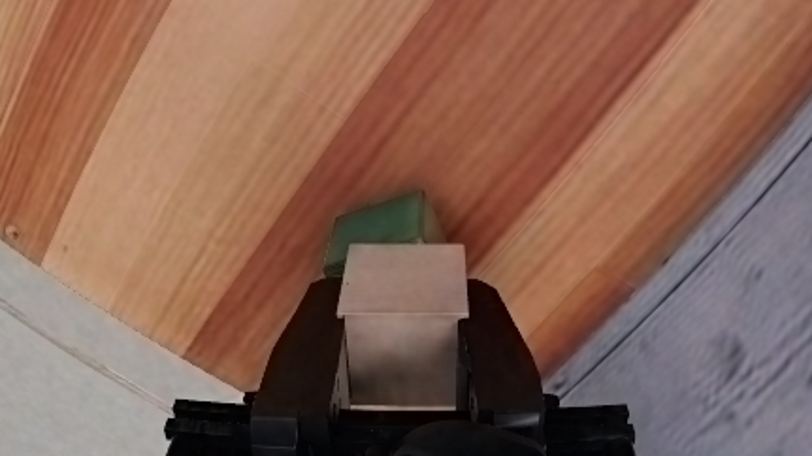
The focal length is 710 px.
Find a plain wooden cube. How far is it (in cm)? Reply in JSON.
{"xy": [415, 355], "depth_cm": 15.6}
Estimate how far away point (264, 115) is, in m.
0.197
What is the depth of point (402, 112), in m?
0.197
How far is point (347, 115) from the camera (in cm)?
19.7
